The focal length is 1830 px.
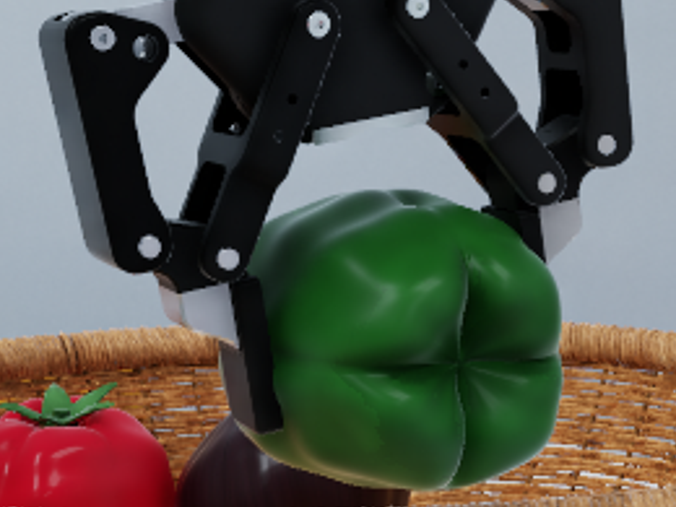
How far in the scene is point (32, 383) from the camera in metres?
0.719

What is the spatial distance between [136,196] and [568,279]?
757 millimetres

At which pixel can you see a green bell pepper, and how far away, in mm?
[412,315], 405 mm

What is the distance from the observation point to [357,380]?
41.0cm

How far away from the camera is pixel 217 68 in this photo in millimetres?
421

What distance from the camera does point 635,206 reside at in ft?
3.700

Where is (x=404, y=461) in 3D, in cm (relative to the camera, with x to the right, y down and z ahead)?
(1.5, 4.7, 41.3)

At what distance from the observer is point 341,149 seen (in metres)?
1.157

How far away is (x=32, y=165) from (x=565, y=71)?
76.9 cm

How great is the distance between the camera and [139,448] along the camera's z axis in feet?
2.094

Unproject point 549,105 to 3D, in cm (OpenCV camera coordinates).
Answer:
(5.5, -3.8, 47.4)

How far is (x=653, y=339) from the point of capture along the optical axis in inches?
28.87

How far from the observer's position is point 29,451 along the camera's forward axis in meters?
0.624
